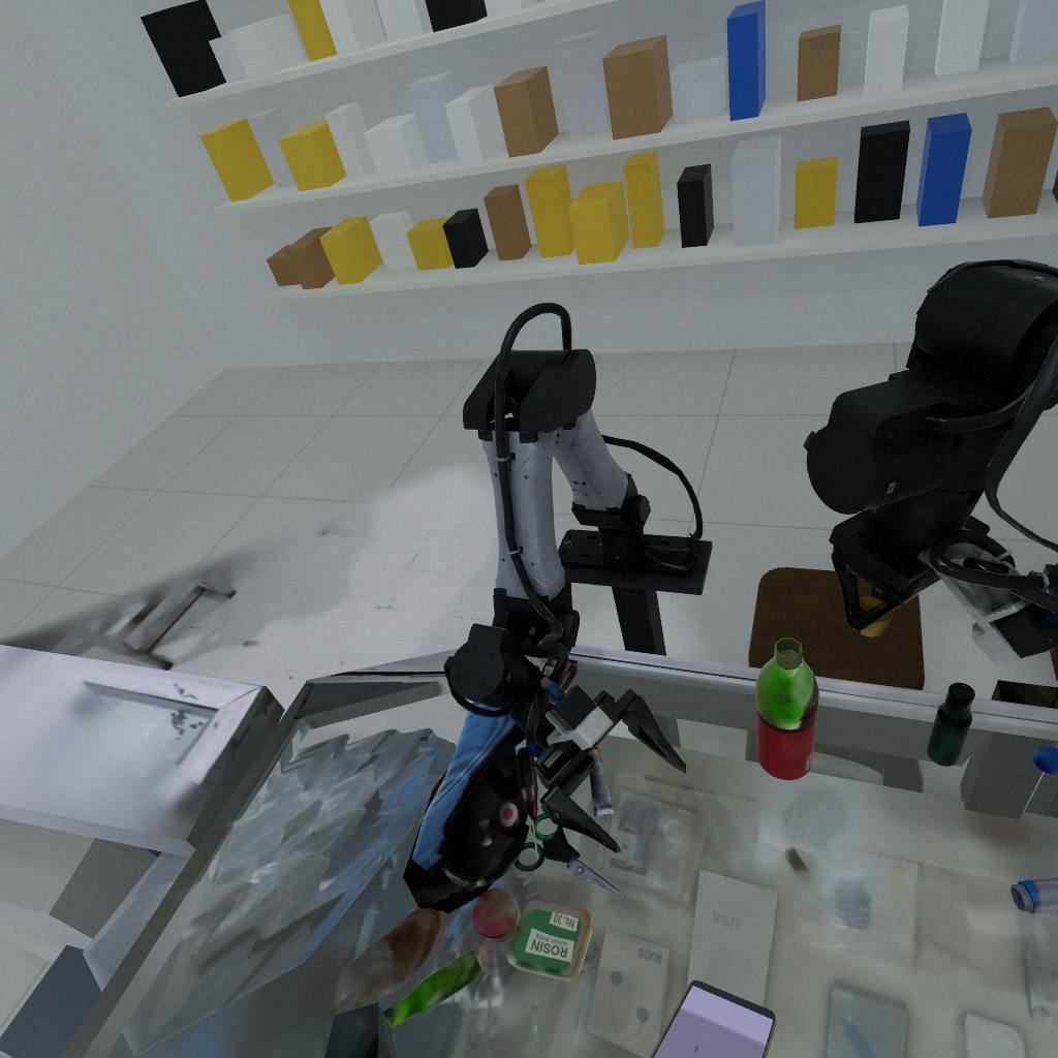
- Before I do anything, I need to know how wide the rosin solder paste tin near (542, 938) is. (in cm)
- 6.8 centimetres
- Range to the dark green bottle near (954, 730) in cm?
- 64.9 centimetres
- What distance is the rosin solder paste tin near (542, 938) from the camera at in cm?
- 63.4 centimetres
